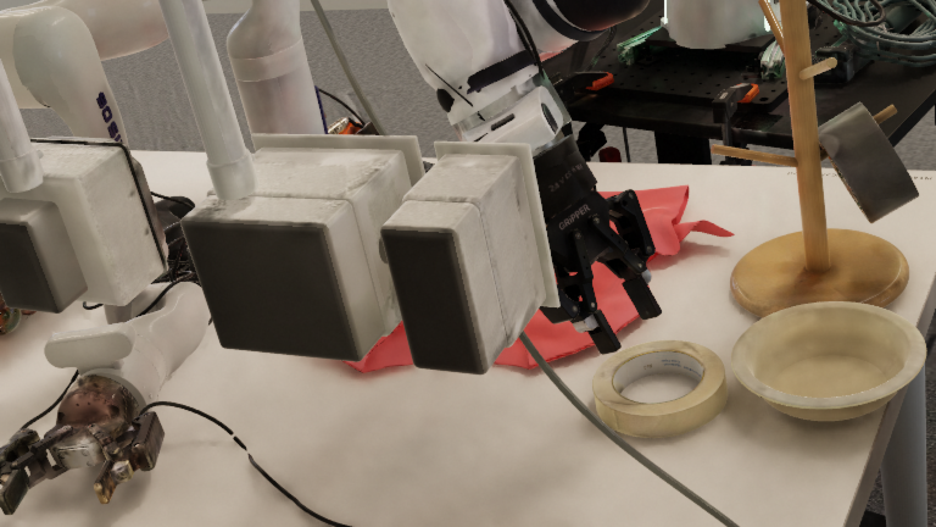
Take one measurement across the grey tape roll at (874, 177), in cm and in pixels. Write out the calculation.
Actual span ~ 10.1 cm
Opposite edges: (837, 115), (895, 209)
Span in the image = sqrt((895 - 837)**2 + (209 - 115)**2) = 110 px
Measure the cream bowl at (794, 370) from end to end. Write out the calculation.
Actual span ~ 15.7 cm
Opposite edges: (731, 361), (925, 361)
Span in the image = 925 - 731 = 194 px
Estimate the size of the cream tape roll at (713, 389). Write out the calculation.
Actual span ~ 11.3 cm
Opposite edges: (594, 398), (726, 379)
Span in the image = sqrt((726 - 594)**2 + (398 - 379)**2) = 133 px
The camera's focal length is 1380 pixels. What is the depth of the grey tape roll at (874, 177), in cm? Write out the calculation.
Depth = focal length * actual span / span in the image = 1380 * 10.1 / 110 = 126.7 cm
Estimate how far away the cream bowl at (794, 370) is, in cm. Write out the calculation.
Depth = focal length * actual span / span in the image = 1380 * 15.7 / 194 = 111.7 cm
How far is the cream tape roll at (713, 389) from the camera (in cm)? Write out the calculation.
Depth = focal length * actual span / span in the image = 1380 * 11.3 / 133 = 117.2 cm
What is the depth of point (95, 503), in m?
1.245
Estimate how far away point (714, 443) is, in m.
1.141
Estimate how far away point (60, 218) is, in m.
0.935
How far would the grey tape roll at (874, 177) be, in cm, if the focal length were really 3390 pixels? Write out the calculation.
Depth = focal length * actual span / span in the image = 3390 * 10.1 / 110 = 311.3 cm
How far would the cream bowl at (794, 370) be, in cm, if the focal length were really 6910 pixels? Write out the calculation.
Depth = focal length * actual span / span in the image = 6910 * 15.7 / 194 = 559.2 cm
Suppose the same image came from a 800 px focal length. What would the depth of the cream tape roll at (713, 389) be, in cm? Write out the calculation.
Depth = focal length * actual span / span in the image = 800 * 11.3 / 133 = 68.0 cm
